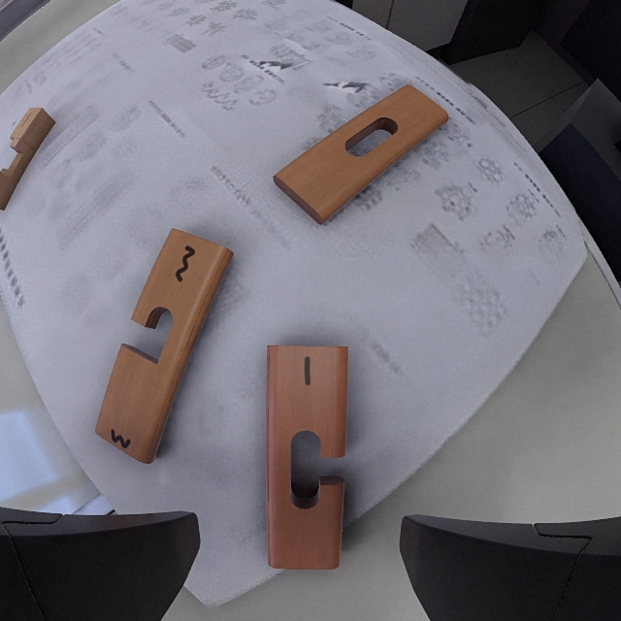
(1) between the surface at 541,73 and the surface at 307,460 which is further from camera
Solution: The surface at 541,73.
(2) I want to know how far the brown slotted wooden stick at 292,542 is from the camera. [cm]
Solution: 9.7 cm.
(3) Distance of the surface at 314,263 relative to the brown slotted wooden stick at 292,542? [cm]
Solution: 10.8 cm.
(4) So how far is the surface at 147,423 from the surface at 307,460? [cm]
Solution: 6.2 cm.
